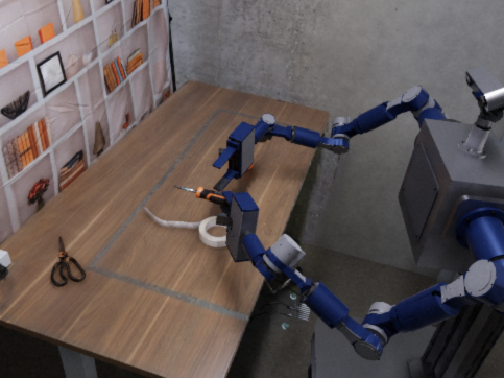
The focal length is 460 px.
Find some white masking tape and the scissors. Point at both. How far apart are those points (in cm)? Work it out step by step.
White masking tape: pixel (219, 242), depth ≈ 137.7 cm
Scissors: pixel (62, 249), depth ≈ 129.9 cm
Difference in the image plane ≈ 43.7 cm
Depth difference = 137.7 − 129.9 = 7.8 cm
Total distance = √(difference in the image plane² + depth difference²) = √(43.7² + 7.8²) = 44.4 cm
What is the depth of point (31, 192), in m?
1.353
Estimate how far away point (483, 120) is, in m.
1.036
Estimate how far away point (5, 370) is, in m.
1.882
